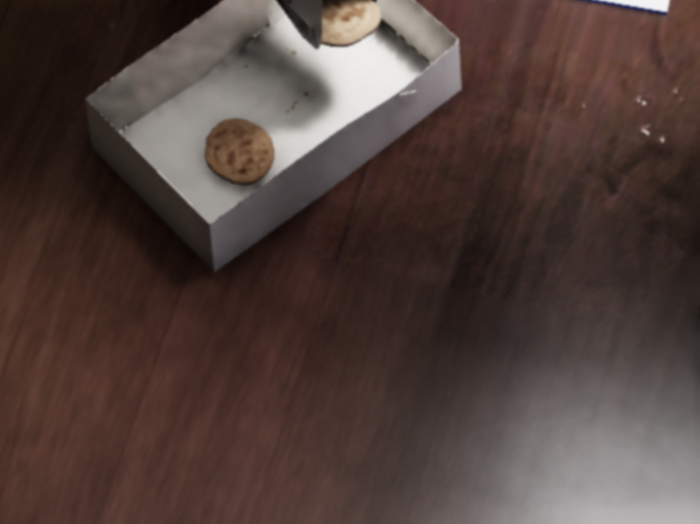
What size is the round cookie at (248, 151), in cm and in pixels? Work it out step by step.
Physical span ≈ 3.6 cm
Edges: (204, 151), (273, 151)
Span in the image = 273 − 204 = 69 px
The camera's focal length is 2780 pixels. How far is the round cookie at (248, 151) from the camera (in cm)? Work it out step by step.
Depth = focal length × physical span / span in the image = 2780 × 3.6 / 69 = 145.0 cm
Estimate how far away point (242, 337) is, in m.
1.402
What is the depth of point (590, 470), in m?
1.350
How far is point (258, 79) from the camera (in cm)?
148.2
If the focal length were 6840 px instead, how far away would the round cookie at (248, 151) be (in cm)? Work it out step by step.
Depth = focal length × physical span / span in the image = 6840 × 3.6 / 69 = 356.9 cm
